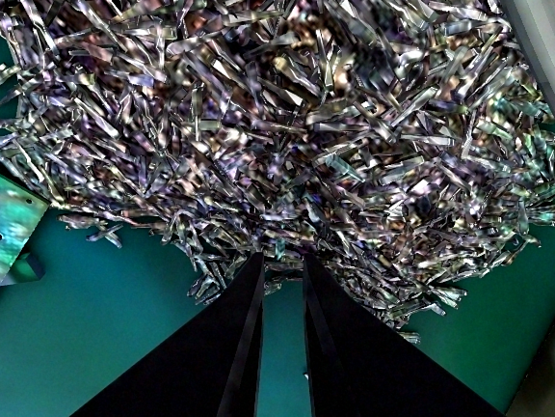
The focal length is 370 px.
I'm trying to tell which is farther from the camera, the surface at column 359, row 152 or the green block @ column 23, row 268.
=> the green block @ column 23, row 268
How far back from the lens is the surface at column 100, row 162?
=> 11.1 cm
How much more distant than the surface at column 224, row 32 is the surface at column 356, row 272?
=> 4.1 cm
